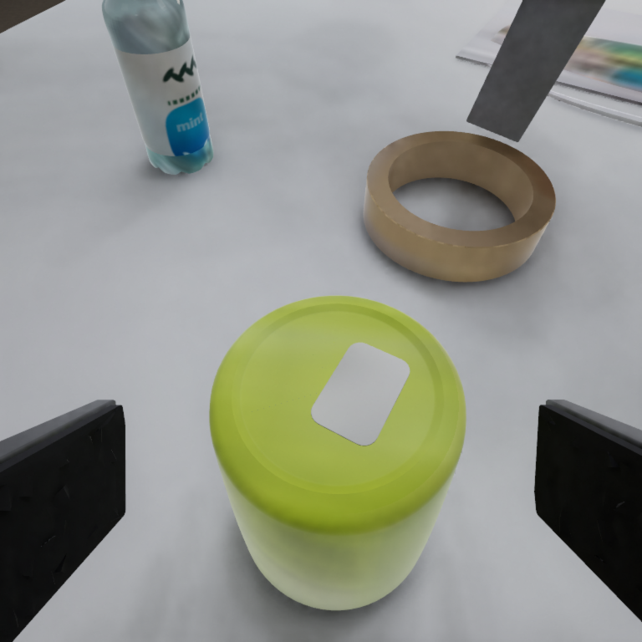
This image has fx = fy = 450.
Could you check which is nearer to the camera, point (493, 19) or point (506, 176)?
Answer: Going with point (506, 176).
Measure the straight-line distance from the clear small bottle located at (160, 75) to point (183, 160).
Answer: ~5.0 cm
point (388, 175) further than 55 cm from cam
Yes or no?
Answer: No
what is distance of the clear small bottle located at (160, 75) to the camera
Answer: It's roughly 23.2 cm from the lens.
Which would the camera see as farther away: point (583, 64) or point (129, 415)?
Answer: Point (583, 64) is further.
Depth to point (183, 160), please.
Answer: Around 27.3 cm.
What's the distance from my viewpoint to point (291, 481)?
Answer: Estimated at 8.3 cm.
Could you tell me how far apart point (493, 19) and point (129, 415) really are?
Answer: About 46.4 cm, straight-line.
